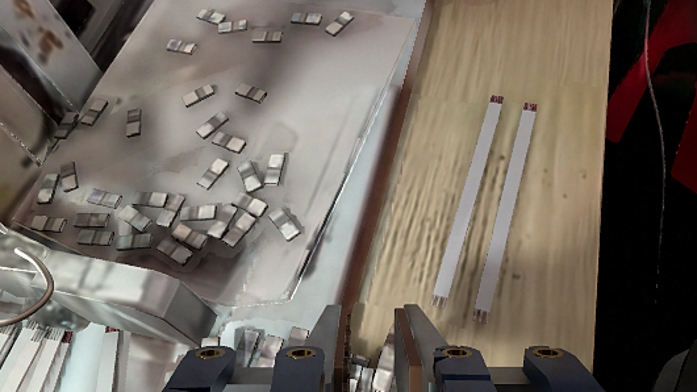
Q1. Is the gap between the camera and pixel column 266, row 251 smaller than 14 inches? True or false?
A1. true

Q2. Camera-to-pixel column 503, row 208 range in inches?
A2. 10.0 inches

Q3. Pixel column 334, row 220 vs pixel column 212, row 91, which is nearer the lens?
A3. pixel column 334, row 220

Q4. Pick the farther one: pixel column 28, row 33 or pixel column 121, row 276.
A4. pixel column 28, row 33

Q5. What distance separates pixel column 105, row 262 from the camera in inches?
A5. 8.0 inches

Q6. Not the pixel distance, the real one: how far is pixel column 212, row 91 from pixel column 105, row 262 in inches?
A6. 4.4 inches

Q7. Tell me how far it is between pixel column 334, row 220 and pixel column 28, row 33. Answer in inches.
A7. 6.2 inches

